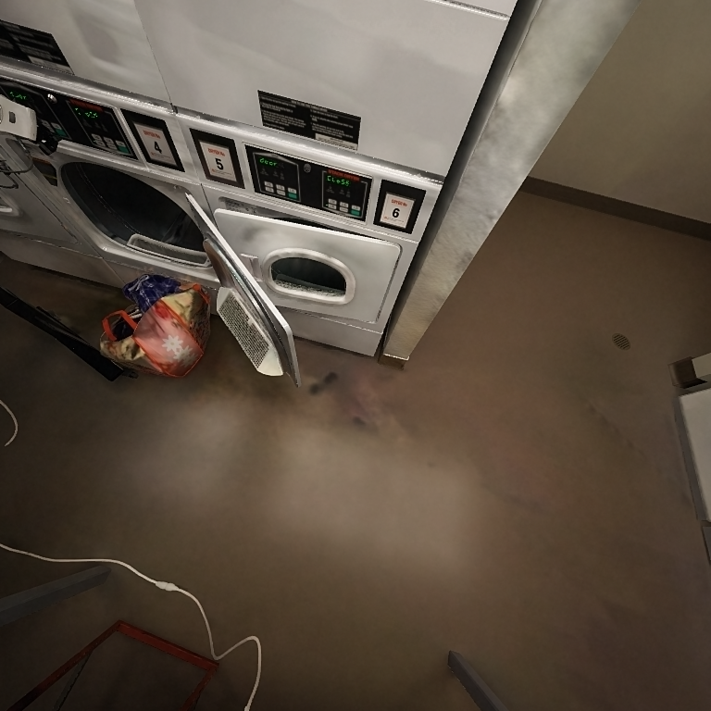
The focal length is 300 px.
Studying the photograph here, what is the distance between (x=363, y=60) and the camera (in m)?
0.565

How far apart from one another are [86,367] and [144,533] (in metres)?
0.886

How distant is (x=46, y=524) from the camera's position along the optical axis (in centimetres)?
125.3

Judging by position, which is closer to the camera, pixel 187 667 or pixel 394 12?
pixel 394 12

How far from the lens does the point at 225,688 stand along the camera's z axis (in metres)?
1.110

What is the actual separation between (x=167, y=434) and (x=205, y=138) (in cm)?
127.3

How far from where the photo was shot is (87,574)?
1110mm

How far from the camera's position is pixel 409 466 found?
1.508m

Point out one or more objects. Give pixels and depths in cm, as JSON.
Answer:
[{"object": "laundry bag", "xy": [170, 346], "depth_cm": 138.1}, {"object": "dryer door", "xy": [328, 273], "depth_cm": 108.7}]

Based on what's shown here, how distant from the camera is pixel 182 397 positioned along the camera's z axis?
5.008 feet

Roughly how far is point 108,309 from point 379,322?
1.536 m

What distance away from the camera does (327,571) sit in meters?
1.291

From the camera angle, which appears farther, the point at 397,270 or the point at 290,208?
the point at 397,270

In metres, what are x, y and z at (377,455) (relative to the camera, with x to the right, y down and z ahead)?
(0.110, 0.504, 1.514)

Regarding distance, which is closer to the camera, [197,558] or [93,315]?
[197,558]

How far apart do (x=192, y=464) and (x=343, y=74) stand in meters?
1.535

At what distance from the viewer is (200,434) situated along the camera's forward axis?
1463mm

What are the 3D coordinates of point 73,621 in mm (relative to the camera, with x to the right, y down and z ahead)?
(-1075, 1015, 1140)
